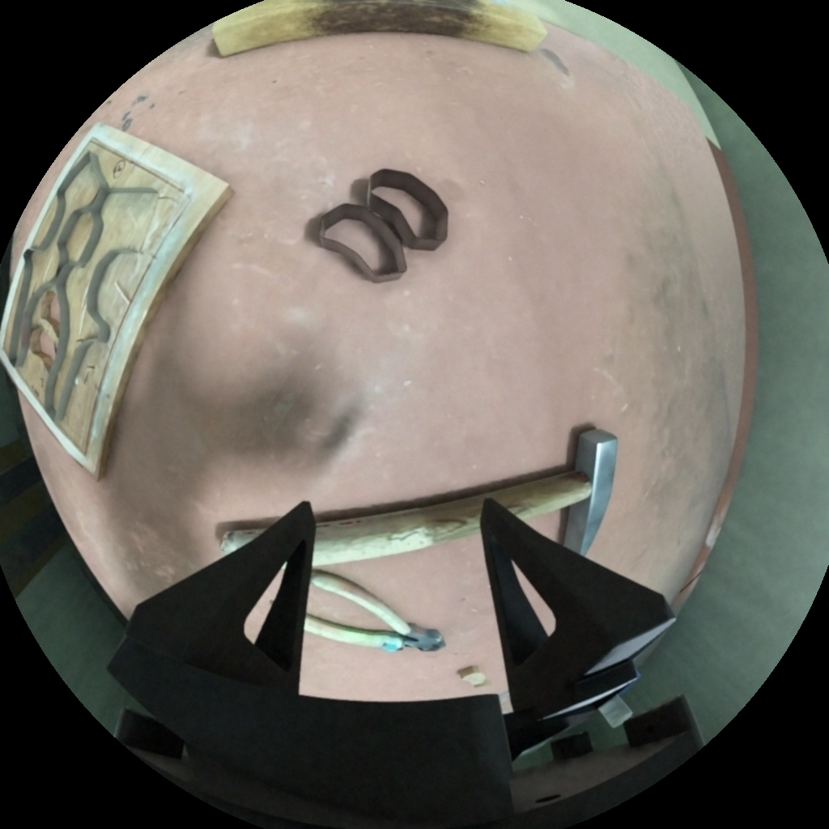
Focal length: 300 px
lateral move to align with the wooden panel at (112, 294):
left 192 mm
required lateral move for the hammer at (591, 477):
right
TCP to the hammer at (591, 477) along tool axis:
76 mm
nearest to tool tip (the pliers at (405, 632) vs the spot at pixel (508, 498)):
the spot at pixel (508, 498)
gripper lateral delta to the dark ring at (386, 178):
left 4 mm
